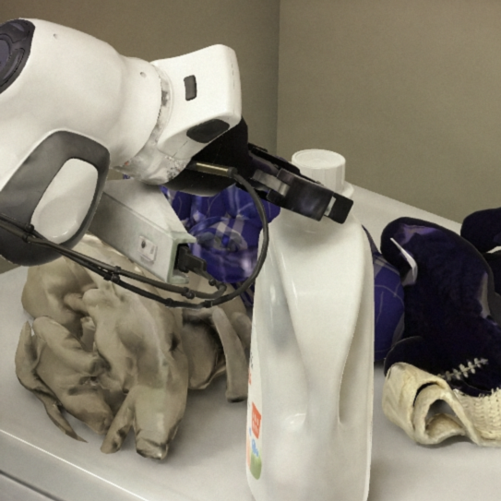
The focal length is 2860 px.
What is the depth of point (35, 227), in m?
2.12
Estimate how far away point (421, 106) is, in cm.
315.3
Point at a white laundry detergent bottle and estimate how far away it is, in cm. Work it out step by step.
Pixel: (312, 354)
Edge pixels: (249, 365), (373, 369)
Size in the image = sqrt((373 - 249)^2 + (369 - 365)^2) = 124 px
Physical size: about 10.7 cm
Depth = focal length * physical size / size in the image = 2860 * 10.7 / 124 = 246.8 cm
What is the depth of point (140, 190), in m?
2.23
